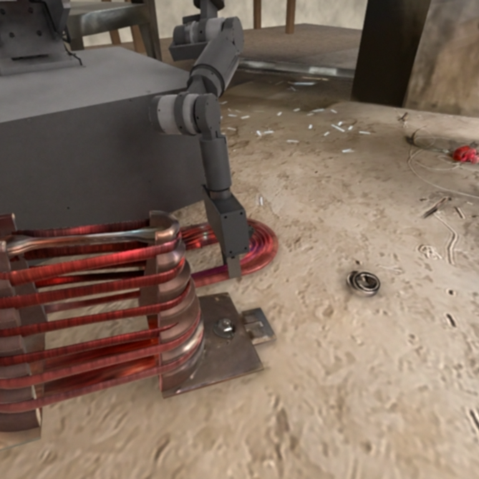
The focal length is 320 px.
1. Tell me the distance from the camera to the small steel bearing.
62 cm
2. How wide is the small steel bearing, for grasping purposes?
6 cm
